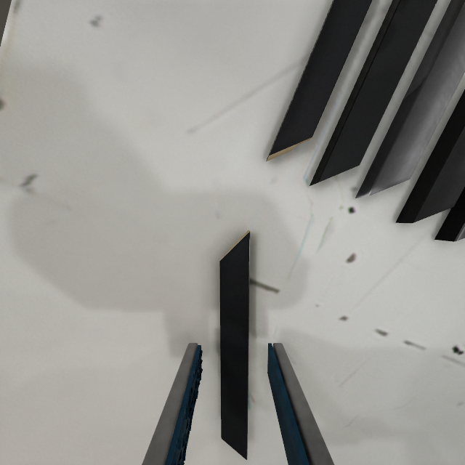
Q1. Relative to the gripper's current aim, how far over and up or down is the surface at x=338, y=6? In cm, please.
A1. right: 5.6 and up: 20.1

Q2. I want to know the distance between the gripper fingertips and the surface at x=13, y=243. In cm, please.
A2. 17.1

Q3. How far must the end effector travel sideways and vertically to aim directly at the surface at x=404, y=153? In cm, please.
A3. right: 10.1 and up: 12.4

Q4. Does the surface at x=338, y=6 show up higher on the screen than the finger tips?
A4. yes

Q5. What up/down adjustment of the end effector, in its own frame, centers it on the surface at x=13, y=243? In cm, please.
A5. up: 6.8

